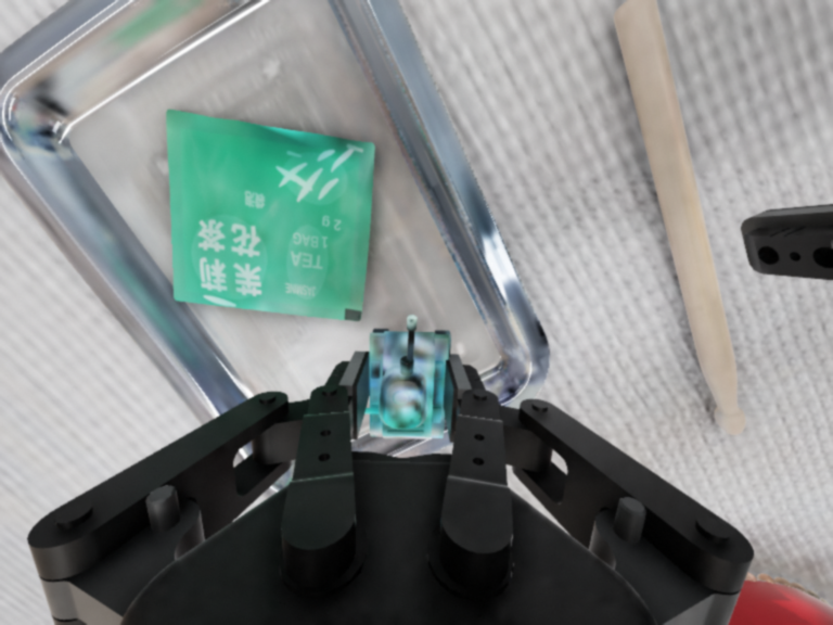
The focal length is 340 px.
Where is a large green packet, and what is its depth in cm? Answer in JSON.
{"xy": [266, 219], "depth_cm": 16.8}
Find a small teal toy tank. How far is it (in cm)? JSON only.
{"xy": [418, 404], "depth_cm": 13.6}
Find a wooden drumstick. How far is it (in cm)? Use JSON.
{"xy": [645, 39], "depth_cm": 14.5}
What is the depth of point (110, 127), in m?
0.16
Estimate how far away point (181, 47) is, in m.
0.15
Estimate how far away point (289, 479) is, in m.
0.20
